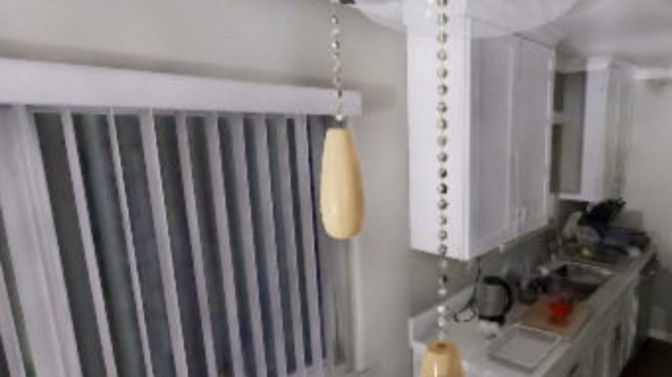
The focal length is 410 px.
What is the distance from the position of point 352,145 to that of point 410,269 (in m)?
1.817

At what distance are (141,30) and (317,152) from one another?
612 mm

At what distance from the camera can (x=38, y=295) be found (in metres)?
1.244

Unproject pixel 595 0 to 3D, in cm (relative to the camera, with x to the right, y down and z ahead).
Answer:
(105.7, -76.8, 143.8)

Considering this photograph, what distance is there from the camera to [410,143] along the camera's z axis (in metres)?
1.805

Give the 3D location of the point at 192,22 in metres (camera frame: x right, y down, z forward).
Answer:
(-0.341, -0.444, 1.280)

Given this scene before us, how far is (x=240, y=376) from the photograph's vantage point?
1489 mm

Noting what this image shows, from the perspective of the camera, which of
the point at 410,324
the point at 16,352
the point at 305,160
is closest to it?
the point at 16,352

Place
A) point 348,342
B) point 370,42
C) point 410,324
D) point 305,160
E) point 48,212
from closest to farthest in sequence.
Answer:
point 48,212 < point 305,160 < point 370,42 < point 348,342 < point 410,324

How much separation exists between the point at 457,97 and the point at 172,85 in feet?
3.136

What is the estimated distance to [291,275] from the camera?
62.22 inches

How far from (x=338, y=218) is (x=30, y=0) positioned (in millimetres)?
1188

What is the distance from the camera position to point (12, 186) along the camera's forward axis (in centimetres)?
120.4

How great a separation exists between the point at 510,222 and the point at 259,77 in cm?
124.9

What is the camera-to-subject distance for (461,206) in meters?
1.607

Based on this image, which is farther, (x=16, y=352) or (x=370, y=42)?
(x=370, y=42)

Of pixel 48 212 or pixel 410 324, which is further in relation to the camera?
pixel 410 324

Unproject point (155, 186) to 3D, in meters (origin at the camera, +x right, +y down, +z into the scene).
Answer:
(-0.447, 0.001, 1.310)

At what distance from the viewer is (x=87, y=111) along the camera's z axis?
1.265 m

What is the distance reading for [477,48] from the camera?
1530 millimetres

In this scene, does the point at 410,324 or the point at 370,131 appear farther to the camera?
the point at 410,324

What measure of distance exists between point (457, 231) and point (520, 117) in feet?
2.174

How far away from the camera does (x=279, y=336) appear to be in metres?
1.558
